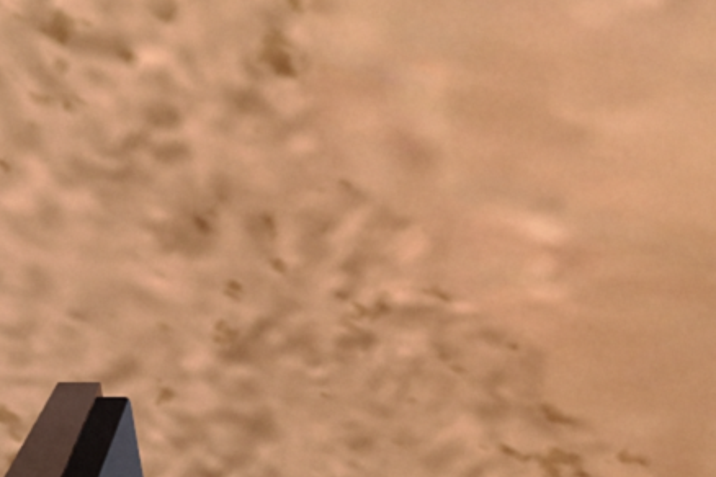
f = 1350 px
### How far must the end effector move forward until its tips are level with the spot at (404, 257)? Tell me briefly.
Around 31.2 centimetres to go.

### Tell me whether the jaws would still fall short of the spot at (129, 89) once pushed 50 centimetres along their axis. True or false?
false

### Is the gripper to the left of the spot at (404, 257) in the image? True or false?
false

